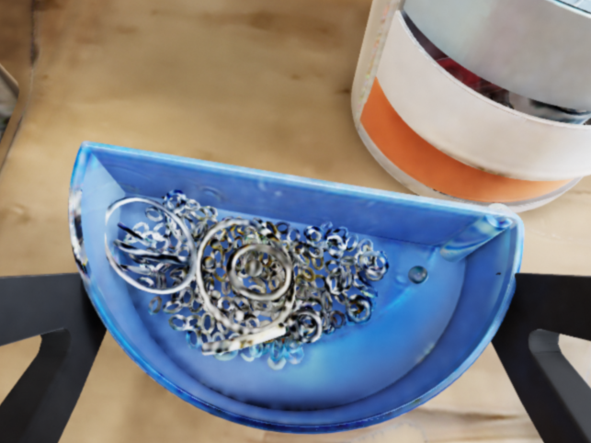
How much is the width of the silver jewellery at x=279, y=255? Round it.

2 centimeters

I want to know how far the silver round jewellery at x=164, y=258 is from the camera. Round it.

9 centimeters

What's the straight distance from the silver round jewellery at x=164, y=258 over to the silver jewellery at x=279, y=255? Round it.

3 centimeters

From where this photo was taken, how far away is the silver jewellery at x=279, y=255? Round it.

9 centimeters

